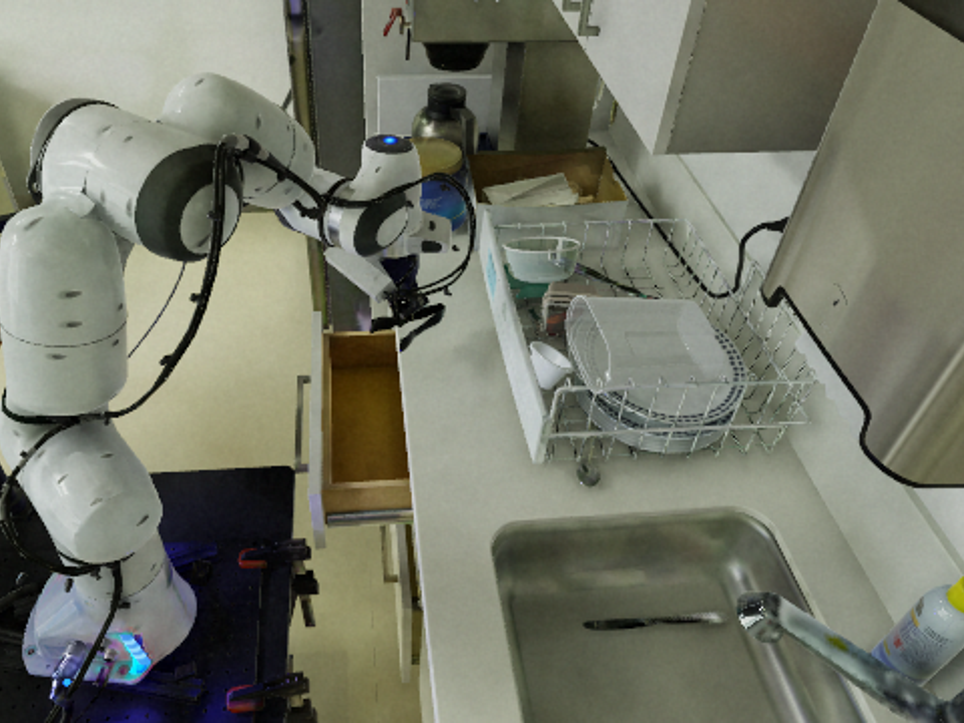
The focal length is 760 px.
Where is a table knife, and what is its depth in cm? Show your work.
Position in the image: (681, 617)
Edges: (584, 626), (728, 616)
Span in pixels = sqrt((728 - 584)^2 + (626 - 616)^2) = 144 px
Real span ≈ 22.4 cm
Distance from the camera = focal length * real span / span in pixels = 760 * 22.4 / 144 = 118.2 cm
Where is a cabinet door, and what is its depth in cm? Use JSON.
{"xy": [641, 45], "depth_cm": 97.3}
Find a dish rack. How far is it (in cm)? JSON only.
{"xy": [519, 352], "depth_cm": 120.1}
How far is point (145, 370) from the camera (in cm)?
251.2
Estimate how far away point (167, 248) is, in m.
0.665
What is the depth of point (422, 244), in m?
1.150
